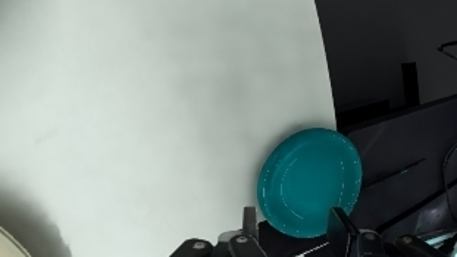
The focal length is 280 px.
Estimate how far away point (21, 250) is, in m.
0.142
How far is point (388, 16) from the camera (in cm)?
110.2
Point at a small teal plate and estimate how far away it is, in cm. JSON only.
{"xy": [300, 212], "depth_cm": 23.8}
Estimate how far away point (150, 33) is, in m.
0.172
